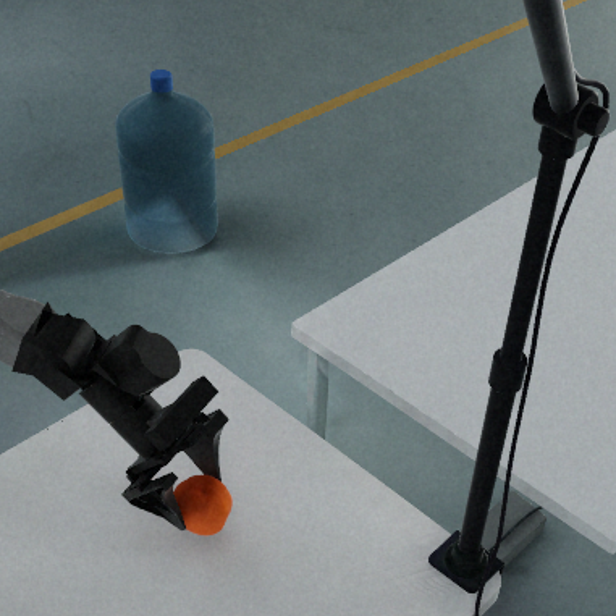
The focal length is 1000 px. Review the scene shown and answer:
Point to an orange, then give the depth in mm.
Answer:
[201,518], 1180 mm

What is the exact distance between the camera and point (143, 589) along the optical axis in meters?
1.174

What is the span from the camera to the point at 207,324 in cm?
273.1

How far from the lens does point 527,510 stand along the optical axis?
218.6 centimetres

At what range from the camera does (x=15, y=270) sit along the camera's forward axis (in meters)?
2.889

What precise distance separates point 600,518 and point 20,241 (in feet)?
7.088

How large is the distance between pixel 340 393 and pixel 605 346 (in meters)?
1.071

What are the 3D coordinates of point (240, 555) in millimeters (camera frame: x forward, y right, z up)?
(1216, -83, -303)

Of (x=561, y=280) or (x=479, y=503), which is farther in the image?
(x=561, y=280)

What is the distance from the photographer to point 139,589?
1174mm

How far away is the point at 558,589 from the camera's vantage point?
2075 mm

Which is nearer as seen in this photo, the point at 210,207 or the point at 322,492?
the point at 322,492

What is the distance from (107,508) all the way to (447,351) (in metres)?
0.563

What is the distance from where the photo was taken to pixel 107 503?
1.275 m

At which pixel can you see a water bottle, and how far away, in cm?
(165, 126), 275.9 cm

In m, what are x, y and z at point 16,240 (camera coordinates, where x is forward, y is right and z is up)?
(3.003, -0.845, 0.194)

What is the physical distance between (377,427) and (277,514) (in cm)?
119.3

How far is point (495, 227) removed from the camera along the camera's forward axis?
5.885ft

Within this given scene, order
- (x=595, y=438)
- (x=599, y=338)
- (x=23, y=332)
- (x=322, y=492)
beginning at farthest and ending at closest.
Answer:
(x=599, y=338) > (x=595, y=438) > (x=322, y=492) > (x=23, y=332)
